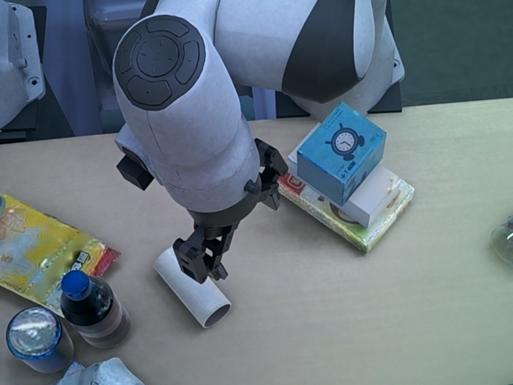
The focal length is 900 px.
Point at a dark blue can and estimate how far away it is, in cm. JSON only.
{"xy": [35, 337], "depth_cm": 101.8}
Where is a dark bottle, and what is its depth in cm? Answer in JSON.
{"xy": [107, 316], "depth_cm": 100.6}
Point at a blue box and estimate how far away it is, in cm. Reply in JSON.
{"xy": [346, 163], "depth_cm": 102.5}
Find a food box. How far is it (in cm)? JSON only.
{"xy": [319, 204], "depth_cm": 112.3}
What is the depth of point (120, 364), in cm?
105.4
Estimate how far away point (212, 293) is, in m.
1.08
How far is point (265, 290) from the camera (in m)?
1.12
